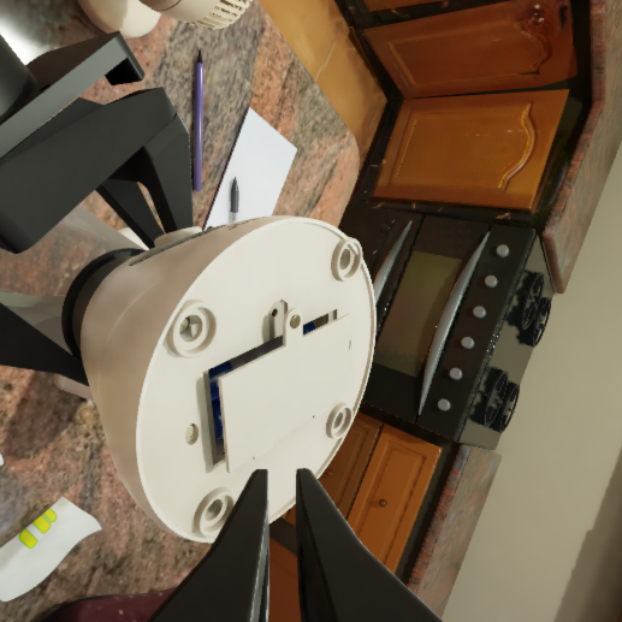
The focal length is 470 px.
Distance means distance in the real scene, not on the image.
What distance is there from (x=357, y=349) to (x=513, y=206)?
186.7cm

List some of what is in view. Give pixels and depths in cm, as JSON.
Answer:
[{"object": "white wavy sheet", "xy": [37, 539], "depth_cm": 45.5}, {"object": "purple pen", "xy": [199, 93], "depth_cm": 48.4}, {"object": "white battery cover", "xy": [282, 379], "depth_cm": 14.0}]

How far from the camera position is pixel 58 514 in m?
0.47

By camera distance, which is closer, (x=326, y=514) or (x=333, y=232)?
(x=326, y=514)

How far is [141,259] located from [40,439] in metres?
0.38

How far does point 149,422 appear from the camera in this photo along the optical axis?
0.372 ft

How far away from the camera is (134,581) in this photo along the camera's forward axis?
0.59 m

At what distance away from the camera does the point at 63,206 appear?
138 millimetres

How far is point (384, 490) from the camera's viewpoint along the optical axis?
176.6 centimetres

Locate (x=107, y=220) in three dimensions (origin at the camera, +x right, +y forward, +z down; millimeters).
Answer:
(-195, 445, -86)

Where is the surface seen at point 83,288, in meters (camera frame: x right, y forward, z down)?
(-0.091, 0.184, -0.009)

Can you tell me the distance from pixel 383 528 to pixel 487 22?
1.81m

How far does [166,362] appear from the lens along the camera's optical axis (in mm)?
113

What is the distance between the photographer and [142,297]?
0.12 metres

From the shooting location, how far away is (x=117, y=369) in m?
0.11

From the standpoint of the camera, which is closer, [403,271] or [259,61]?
[259,61]

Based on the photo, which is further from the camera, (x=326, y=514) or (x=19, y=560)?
(x=19, y=560)

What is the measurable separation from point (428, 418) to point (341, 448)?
443mm
